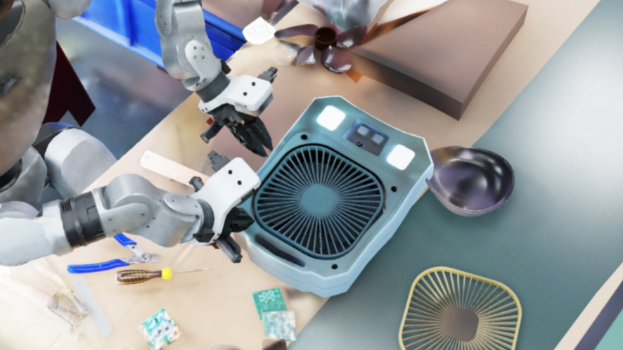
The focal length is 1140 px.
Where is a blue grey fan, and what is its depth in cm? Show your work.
Pixel: (322, 244)
Opposite edges: (271, 153), (391, 237)
Apparent size = √((391 - 271)² + (237 - 153)²) = 146 px
Actual size ≈ 20.6 cm
Distance from the camera = focal length × actual size / apparent size = 1140 × 20.6 / 146 = 160.8 cm
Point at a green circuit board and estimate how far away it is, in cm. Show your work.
Pixel: (264, 302)
Opposite edges: (255, 306), (282, 297)
Apparent size = √((282 - 255)² + (306 - 297)²) = 28 px
Actual size ≈ 3.8 cm
Distance from the camera = focal length × actual size / apparent size = 1140 × 3.8 / 28 = 154.7 cm
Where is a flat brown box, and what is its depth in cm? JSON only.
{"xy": [403, 60], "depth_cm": 172.1}
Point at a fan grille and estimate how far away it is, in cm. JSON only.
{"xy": [464, 331], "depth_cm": 152.0}
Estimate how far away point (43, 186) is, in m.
1.671
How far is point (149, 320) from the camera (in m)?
1.505
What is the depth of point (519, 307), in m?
1.545
